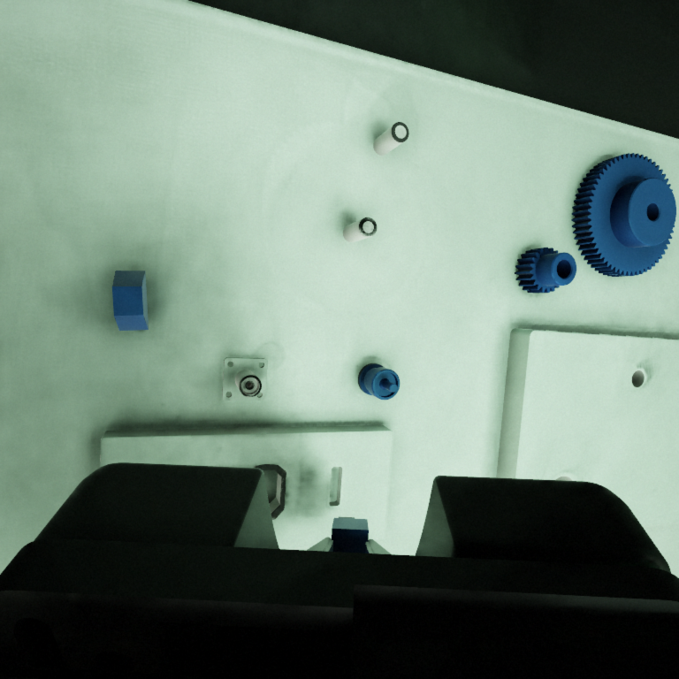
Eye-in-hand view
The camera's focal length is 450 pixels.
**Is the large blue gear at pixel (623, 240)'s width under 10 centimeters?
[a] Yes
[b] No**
[a]

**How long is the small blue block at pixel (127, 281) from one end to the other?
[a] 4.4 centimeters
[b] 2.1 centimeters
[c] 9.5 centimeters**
[b]

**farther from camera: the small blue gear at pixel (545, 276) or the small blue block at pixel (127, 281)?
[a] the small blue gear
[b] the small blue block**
[a]

